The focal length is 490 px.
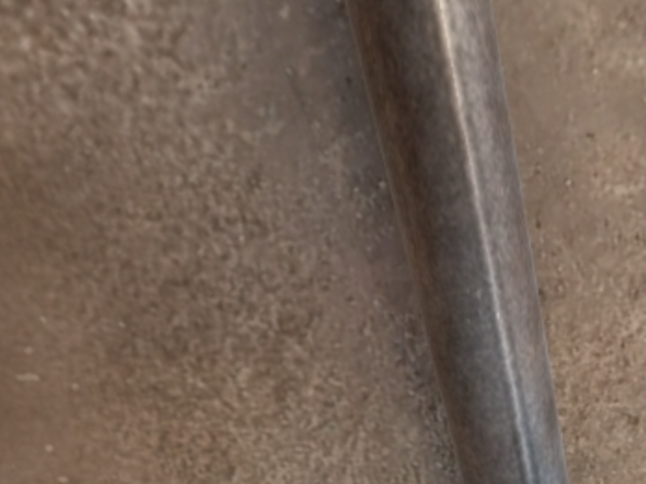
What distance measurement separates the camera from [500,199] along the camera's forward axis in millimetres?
202

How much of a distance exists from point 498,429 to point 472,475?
3.7 cm

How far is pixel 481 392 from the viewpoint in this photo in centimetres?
21.8

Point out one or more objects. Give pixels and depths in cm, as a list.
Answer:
- grey metal pipe (413,73): 19.5 cm

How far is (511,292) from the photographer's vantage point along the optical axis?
0.683ft

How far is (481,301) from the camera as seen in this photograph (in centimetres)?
20.8

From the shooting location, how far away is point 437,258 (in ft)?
0.69

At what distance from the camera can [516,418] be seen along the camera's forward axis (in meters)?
0.22

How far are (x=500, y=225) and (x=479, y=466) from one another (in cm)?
12.2

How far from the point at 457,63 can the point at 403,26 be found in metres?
0.02

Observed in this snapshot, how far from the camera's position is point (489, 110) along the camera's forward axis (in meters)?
0.20

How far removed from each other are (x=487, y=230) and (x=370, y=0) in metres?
0.10

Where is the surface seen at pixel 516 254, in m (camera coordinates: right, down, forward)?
(0.085, 0.007, 0.208)

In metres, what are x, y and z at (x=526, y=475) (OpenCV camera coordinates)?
(0.101, 0.115, 0.222)

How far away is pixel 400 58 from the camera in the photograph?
197 mm
